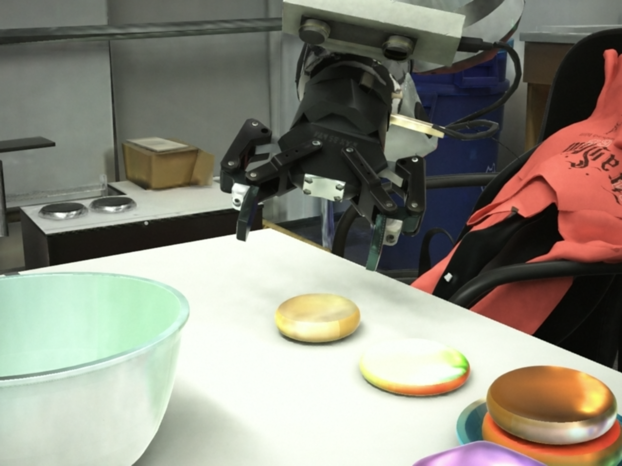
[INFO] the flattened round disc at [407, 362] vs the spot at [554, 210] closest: The flattened round disc at [407, 362]
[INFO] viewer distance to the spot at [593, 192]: 1.21 m
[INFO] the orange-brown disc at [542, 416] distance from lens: 0.43 m
